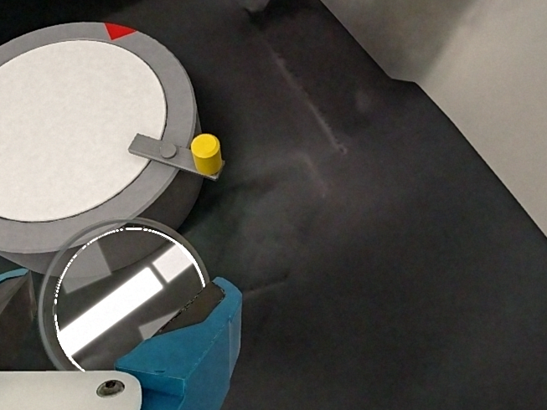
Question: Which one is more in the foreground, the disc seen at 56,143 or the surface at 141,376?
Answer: The surface at 141,376.

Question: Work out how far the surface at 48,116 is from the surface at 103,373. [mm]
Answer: Approximately 242 millimeters.

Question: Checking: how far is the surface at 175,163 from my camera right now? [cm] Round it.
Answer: Approximately 24 centimeters.

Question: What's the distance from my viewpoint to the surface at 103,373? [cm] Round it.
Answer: Approximately 9 centimeters.

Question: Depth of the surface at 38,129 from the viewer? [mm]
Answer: Approximately 256 millimeters.

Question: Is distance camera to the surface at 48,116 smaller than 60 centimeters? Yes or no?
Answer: Yes.

